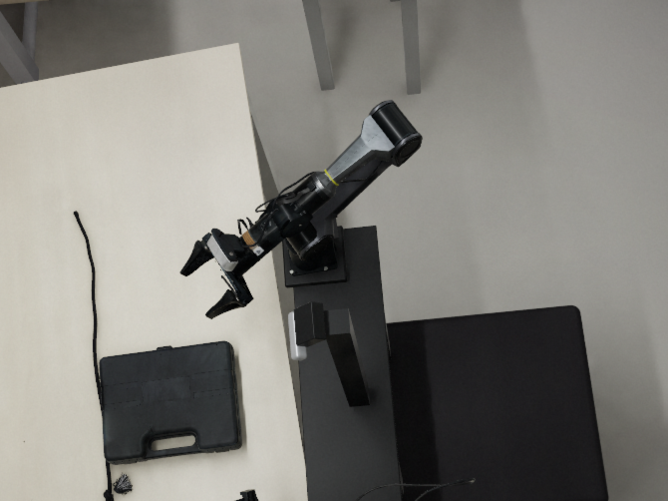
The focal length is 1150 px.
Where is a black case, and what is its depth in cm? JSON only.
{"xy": [182, 378], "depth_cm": 228.2}
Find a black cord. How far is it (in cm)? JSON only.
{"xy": [109, 496], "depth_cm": 226.5}
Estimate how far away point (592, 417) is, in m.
2.43
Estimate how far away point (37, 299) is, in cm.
244.1
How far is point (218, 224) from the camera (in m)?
2.44
